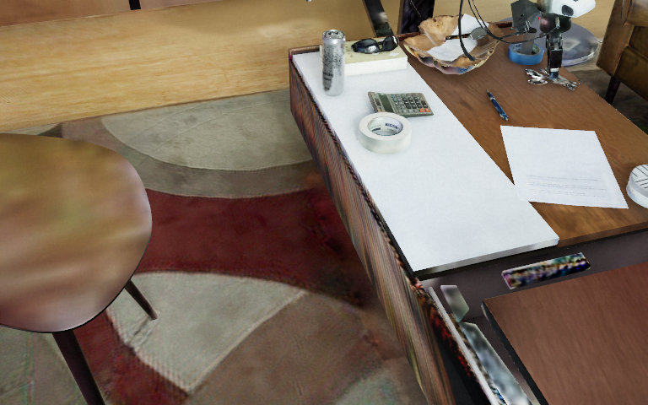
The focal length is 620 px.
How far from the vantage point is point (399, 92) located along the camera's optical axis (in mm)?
1565

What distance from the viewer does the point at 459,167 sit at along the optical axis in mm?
1320

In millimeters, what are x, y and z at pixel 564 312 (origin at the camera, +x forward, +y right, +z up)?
(827, 322, -147)

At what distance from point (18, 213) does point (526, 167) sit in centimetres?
99.5

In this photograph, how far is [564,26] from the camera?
4.837 feet

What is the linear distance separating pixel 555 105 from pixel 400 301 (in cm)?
70.7

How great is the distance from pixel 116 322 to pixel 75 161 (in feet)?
1.671

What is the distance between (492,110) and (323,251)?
0.577 m

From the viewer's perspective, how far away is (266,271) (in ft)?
5.377

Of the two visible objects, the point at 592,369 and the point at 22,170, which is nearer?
the point at 592,369

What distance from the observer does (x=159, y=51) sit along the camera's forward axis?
264.1cm

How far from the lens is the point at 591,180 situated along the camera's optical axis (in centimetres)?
129.2

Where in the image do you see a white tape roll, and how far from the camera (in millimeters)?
(396, 125), 1403 millimeters

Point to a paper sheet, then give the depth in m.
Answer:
(548, 178), 1.296 m

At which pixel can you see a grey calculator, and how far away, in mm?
[405,104], 1491 mm

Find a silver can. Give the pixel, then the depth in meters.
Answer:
[334,85], 1.523 meters

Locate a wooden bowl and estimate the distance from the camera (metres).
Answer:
(436, 27), 1.774 metres

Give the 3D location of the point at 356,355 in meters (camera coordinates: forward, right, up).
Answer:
(1.436, 0.075, -0.355)

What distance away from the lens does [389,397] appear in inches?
53.24

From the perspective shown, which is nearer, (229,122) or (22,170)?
(22,170)

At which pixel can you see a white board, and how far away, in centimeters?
(425,185), 127.2 centimeters

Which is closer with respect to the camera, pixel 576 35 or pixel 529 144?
pixel 529 144

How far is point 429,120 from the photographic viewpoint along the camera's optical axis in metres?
1.464
